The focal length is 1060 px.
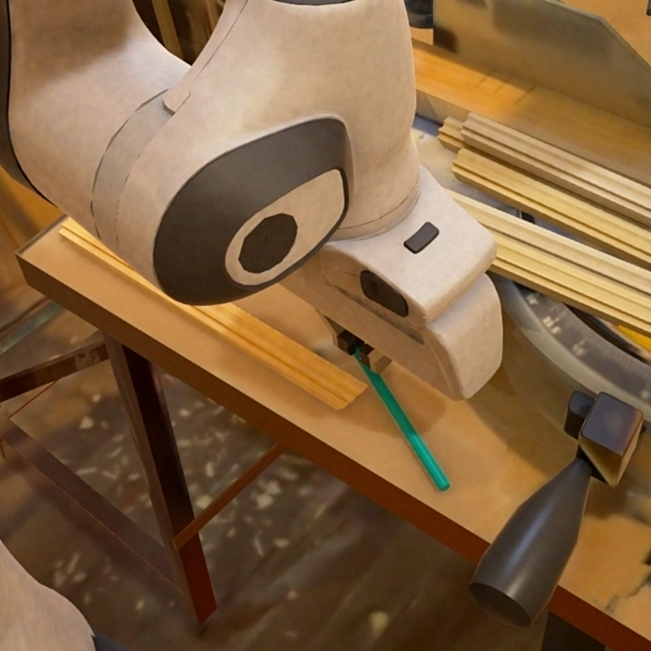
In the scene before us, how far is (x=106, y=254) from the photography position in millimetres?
784

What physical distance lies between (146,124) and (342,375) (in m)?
0.27

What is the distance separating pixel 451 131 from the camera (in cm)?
71.5

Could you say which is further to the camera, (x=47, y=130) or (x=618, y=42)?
(x=618, y=42)

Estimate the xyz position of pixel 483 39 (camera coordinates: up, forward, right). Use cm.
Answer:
(19.7, 72.9, 10.9)

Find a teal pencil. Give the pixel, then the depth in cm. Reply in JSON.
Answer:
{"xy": [436, 471], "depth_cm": 64.1}

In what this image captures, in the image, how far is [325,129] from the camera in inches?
18.70

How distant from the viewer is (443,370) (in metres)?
0.59

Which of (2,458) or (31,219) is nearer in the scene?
(2,458)

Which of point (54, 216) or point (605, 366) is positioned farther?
point (54, 216)

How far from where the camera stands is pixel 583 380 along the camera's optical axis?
596 millimetres

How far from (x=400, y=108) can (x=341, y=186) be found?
0.05m

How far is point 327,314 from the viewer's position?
26.06 inches

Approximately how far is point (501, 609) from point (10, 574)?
0.777 ft

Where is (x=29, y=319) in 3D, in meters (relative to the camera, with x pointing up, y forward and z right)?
(0.008, 1.563, -0.438)

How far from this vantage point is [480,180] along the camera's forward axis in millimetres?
685

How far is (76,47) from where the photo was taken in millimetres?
499

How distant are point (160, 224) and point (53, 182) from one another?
0.08 meters
